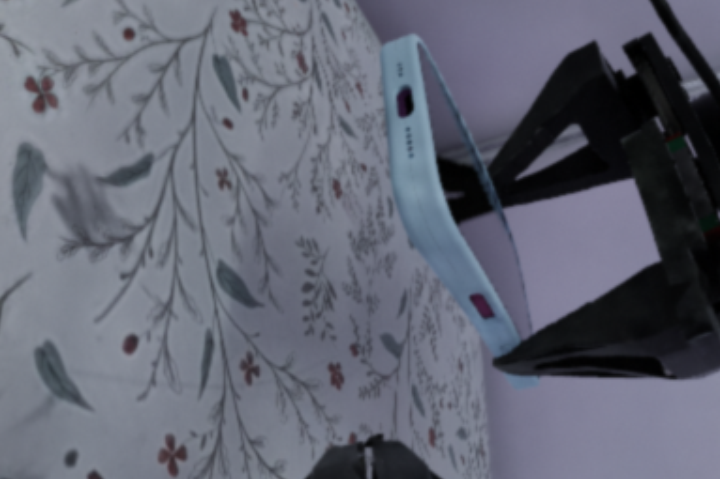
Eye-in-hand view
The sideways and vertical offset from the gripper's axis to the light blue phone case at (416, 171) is 1 cm to the right and 4 cm up.
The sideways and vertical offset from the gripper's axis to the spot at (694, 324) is 9 cm to the right and 0 cm up.
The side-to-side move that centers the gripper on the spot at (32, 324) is 9 cm to the left.
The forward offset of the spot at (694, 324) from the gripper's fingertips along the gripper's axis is 5 cm.
